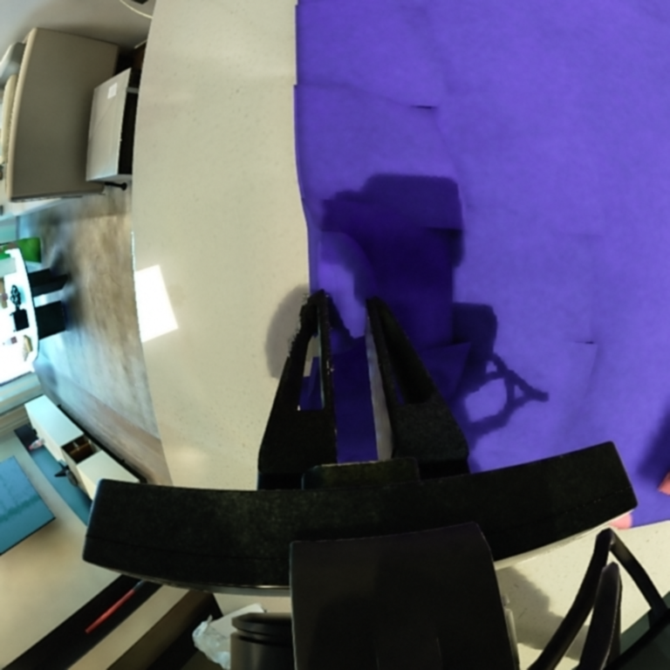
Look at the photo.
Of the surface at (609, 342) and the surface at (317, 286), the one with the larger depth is the surface at (609, 342).
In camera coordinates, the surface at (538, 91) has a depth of 125 mm.
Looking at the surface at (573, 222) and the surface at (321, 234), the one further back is the surface at (573, 222).
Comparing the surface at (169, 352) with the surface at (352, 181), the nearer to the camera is the surface at (352, 181).
